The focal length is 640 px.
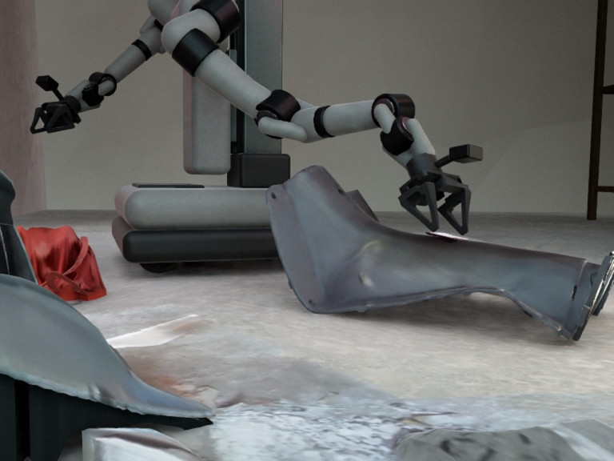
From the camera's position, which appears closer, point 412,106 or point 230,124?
point 412,106

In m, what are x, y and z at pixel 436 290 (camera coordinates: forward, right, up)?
(0.982, 0.197, -0.092)

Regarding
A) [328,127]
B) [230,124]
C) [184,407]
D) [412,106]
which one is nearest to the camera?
[184,407]

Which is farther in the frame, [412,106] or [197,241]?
[197,241]

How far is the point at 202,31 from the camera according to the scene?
4.460 ft

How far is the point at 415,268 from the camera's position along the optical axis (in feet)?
3.341

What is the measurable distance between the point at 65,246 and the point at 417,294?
0.636 metres

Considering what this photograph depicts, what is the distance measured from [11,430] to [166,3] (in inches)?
55.43

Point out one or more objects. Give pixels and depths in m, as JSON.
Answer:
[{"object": "large grey fairing panel", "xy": [327, 270], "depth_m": 1.103}]

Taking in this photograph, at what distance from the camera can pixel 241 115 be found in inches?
62.12

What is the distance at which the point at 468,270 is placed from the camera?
98.9 cm

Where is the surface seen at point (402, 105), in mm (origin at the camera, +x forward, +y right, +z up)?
(1161, 172, 226)

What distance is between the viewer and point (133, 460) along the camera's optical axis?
44.0 cm

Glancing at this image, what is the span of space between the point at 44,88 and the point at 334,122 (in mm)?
907

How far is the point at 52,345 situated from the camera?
0.478 meters

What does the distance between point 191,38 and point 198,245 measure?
432 mm

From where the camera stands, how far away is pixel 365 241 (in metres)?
1.099

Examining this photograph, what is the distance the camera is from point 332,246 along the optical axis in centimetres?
111.4
